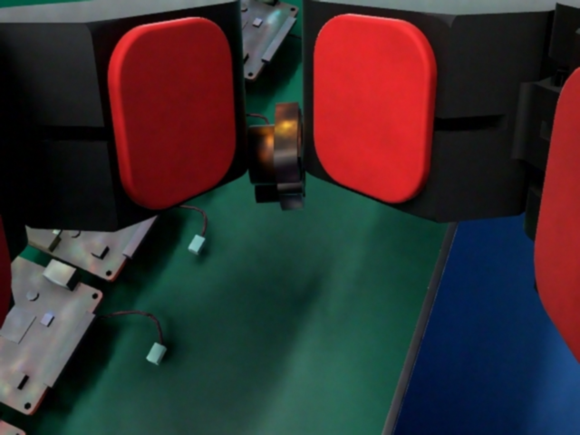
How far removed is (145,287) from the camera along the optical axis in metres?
0.203

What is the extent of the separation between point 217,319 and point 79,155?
0.310 feet

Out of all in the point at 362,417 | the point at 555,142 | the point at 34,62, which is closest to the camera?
the point at 555,142

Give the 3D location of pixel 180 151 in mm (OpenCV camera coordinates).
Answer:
(-21, -13, 124)

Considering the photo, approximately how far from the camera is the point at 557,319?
0.085m

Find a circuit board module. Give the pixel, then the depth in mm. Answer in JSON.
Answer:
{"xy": [55, 331], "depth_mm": 181}

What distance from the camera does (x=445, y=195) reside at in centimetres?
11.9

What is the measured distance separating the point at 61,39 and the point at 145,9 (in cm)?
2.0

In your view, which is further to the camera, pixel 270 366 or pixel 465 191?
pixel 270 366

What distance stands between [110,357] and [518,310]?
90.2cm

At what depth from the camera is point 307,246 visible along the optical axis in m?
0.207

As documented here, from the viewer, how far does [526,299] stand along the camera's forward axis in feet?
3.276

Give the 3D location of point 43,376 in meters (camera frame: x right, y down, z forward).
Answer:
(-0.068, 0.043, 0.175)

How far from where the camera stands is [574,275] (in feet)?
0.260

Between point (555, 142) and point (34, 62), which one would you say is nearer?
point (555, 142)

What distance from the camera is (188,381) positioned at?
0.618ft

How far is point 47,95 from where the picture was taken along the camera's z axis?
0.110m
